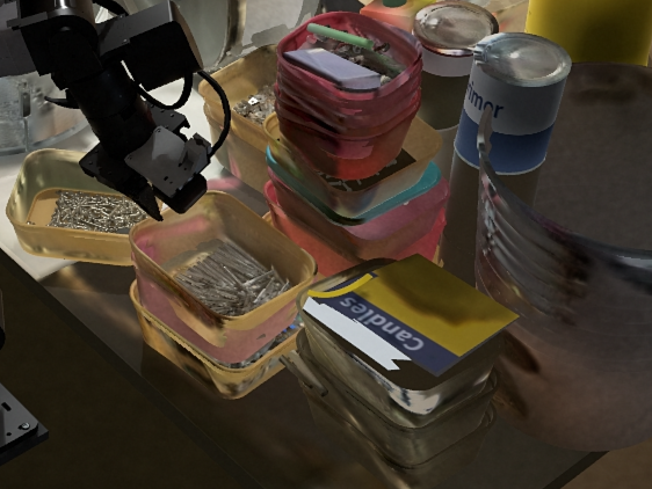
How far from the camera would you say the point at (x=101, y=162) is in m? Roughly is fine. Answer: 1.5 m
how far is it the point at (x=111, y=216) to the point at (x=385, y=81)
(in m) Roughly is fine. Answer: 0.5 m
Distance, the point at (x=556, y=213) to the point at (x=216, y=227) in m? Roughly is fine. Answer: 0.4 m
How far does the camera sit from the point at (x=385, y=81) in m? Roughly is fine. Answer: 1.6 m
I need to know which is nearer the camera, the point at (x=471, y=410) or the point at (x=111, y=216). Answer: The point at (x=471, y=410)
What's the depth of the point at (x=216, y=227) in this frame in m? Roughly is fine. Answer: 1.8 m
